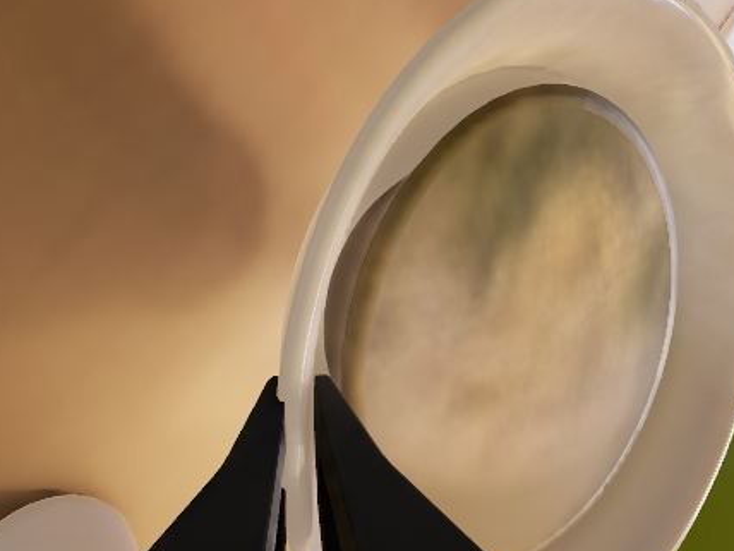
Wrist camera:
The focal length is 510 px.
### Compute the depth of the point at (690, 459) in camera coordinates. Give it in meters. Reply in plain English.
In camera coordinates, the point at (690, 459) has a depth of 0.203 meters.

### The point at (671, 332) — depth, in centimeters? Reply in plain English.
In camera coordinates, the point at (671, 332) has a depth of 21.1 centimeters.

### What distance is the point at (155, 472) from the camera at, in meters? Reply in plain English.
In this image, the depth of the point at (155, 472) is roughly 0.230 meters.

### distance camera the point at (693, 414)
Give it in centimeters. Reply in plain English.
In camera coordinates, the point at (693, 414) has a depth of 20.7 centimeters.

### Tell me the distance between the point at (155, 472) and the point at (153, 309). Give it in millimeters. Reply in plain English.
The point at (153, 309) lies at a distance from the point at (155, 472) of about 78 millimeters.

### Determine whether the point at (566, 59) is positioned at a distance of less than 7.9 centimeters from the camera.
no

